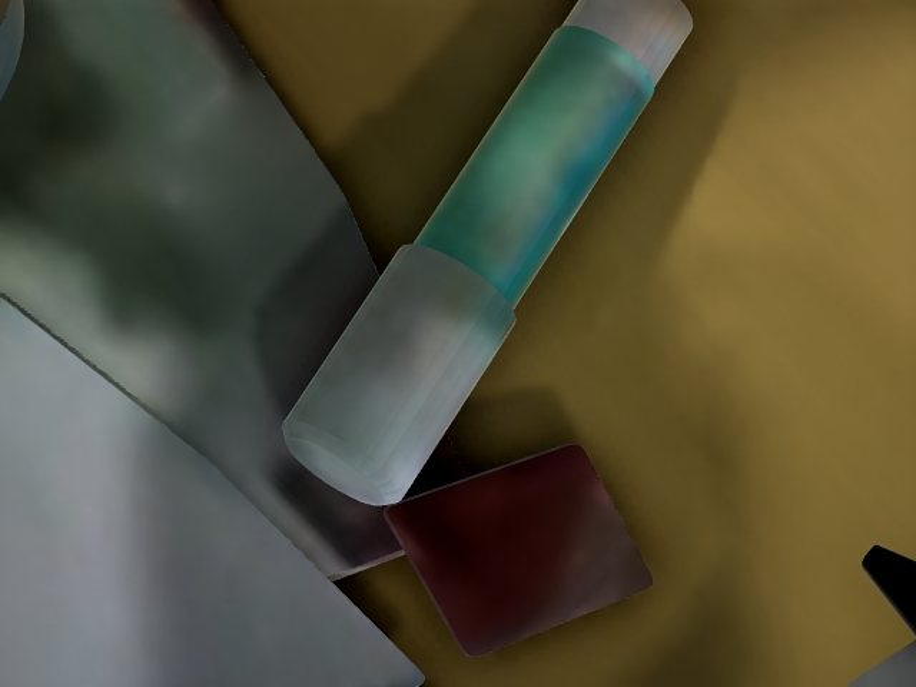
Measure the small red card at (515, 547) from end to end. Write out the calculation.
Actual size ≈ 3.5 cm
Edge pixels: (423, 584), (615, 508)
Size in the image = √((615 - 423)² + (584 - 508)²) = 206 px
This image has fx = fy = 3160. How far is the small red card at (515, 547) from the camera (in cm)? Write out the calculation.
Depth = focal length · actual size / size in the image = 3160 · 3.5 / 206 = 53.7 cm
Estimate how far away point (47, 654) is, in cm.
52.0
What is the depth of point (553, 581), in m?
0.527
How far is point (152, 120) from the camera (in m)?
0.538
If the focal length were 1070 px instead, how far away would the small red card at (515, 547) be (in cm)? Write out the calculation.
Depth = focal length · actual size / size in the image = 1070 · 3.5 / 206 = 18.2 cm
